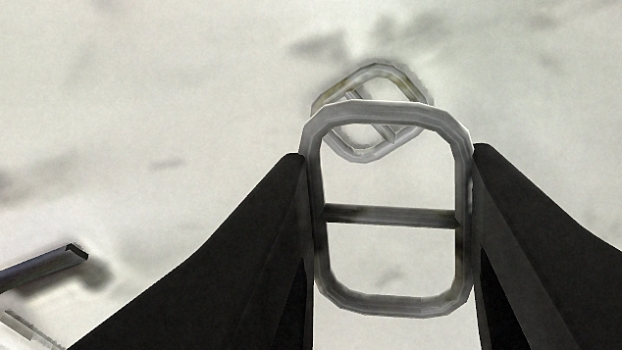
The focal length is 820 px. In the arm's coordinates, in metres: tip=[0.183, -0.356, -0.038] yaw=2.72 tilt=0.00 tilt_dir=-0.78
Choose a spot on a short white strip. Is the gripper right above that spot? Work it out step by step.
Short white strip: at (9, 340)
Spot straight below the gripper: (381, 30)
Offset right in the picture: about -0.089 m
Offset up in the picture: about -0.076 m
Picture right, in the arm's axes = (cos(yaw), sin(yaw)) = (cos(2.72), sin(2.72)) = (-0.912, 0.409)
Picture up, in the arm's axes = (-sin(yaw), cos(yaw)) = (-0.409, -0.912)
Move = offset right * picture right + offset up * picture up = -0.089 * (-0.912, 0.409) + (-0.076) * (-0.409, -0.912) = (0.112, 0.033) m
Target = tip + move = (0.183, -0.356) + (0.112, 0.033) = (0.295, -0.323) m
Distance to move = sqrt(0.112^2 + 0.033^2) = 0.117 m
Lined up (within 0.02 m)? 0.117 >= 0.02, so no
